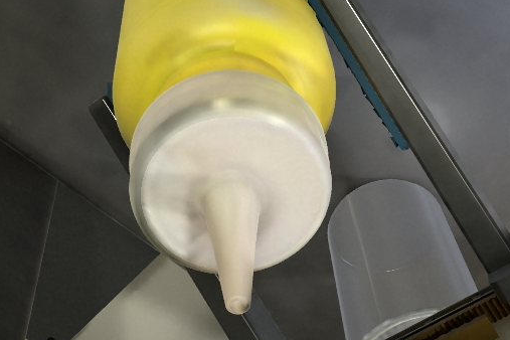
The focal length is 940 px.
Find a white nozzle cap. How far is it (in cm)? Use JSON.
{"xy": [221, 169], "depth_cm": 18.8}
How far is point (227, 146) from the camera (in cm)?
18.6
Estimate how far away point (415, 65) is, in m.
0.45
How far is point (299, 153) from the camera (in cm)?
18.7
